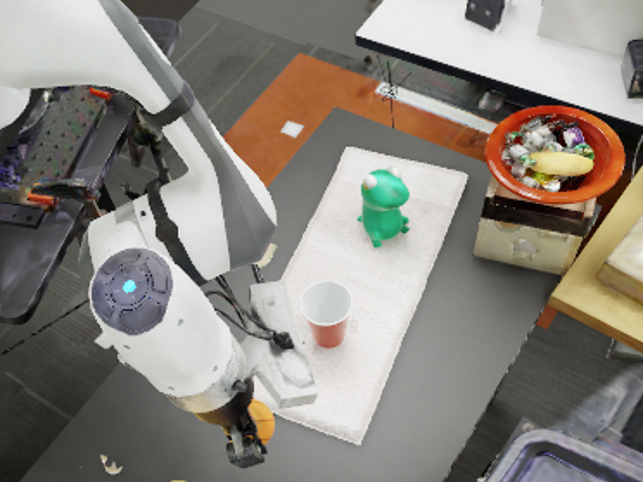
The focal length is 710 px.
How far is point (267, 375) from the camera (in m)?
0.679
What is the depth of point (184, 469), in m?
0.994
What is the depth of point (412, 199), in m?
1.173
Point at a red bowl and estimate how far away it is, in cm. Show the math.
Location: (600, 182)
Edges: (485, 155), (623, 155)
Span in the image = 623 − 485 = 138 px
True span ≈ 17.6 cm
Distance = focal length × true span / span in the image = 710 × 17.6 / 138 = 90.6 cm
